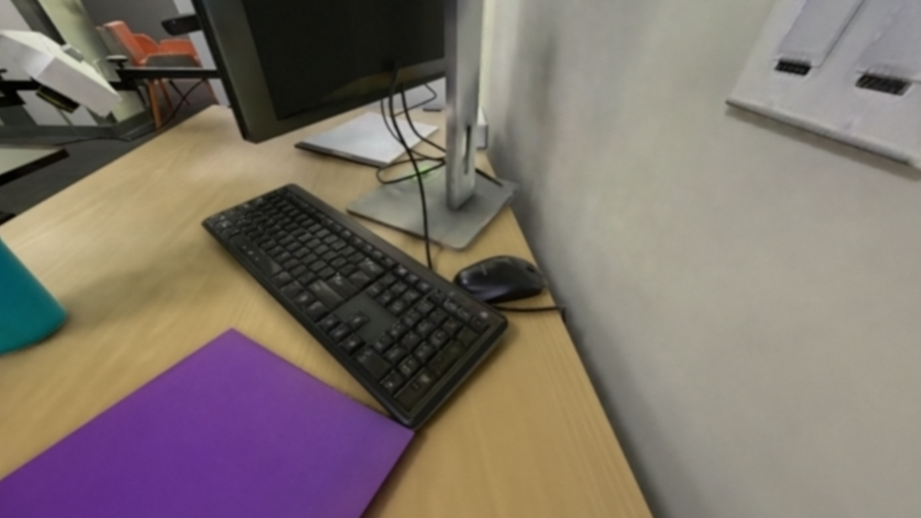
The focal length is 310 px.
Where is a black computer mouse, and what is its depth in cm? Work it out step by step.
Pixel: (480, 280)
Edge pixels: (495, 256), (503, 303)
Span in the image = √((503 − 495)² + (303 − 256)²) = 48 px
Physical span ≈ 5.8 cm
Depth = focal length × physical span / span in the image = 310 × 5.8 / 48 = 37.5 cm
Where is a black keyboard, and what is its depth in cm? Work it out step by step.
Pixel: (393, 303)
Edge pixels: (305, 329), (390, 243)
Span in the image = √((390 − 305)² + (329 − 243)²) = 121 px
Physical span ≈ 14.2 cm
Depth = focal length × physical span / span in the image = 310 × 14.2 / 121 = 36.4 cm
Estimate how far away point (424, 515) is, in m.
0.219
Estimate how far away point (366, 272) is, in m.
0.366
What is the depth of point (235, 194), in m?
0.534
